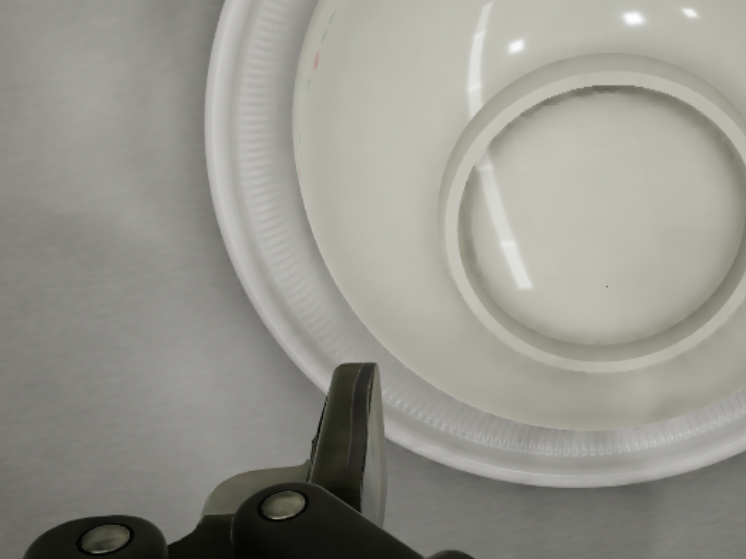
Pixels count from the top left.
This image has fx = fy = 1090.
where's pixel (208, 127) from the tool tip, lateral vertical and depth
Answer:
Along the gripper's own axes, pixel (208, 127) is offset from the fingertips by 107mm left, 3mm up and 156mm forward.
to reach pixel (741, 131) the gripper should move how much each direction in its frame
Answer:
To bring the fingertips to pixel (741, 131), the gripper must move 31mm right, 19mm up and 88mm forward.
